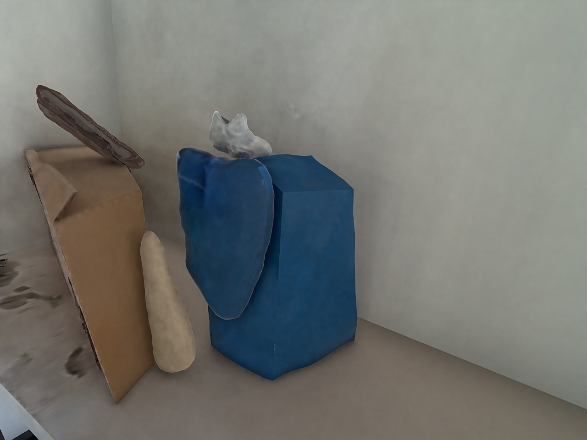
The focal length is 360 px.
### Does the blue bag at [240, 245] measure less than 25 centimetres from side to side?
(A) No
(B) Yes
B

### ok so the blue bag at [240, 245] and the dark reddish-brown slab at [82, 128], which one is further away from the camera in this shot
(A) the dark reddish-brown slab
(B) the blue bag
A

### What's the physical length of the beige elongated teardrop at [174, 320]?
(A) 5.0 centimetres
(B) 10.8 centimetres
B

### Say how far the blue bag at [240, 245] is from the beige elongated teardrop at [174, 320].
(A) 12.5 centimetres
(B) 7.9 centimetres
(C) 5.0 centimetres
B

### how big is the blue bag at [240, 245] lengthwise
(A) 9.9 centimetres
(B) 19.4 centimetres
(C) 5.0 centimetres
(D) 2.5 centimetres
B

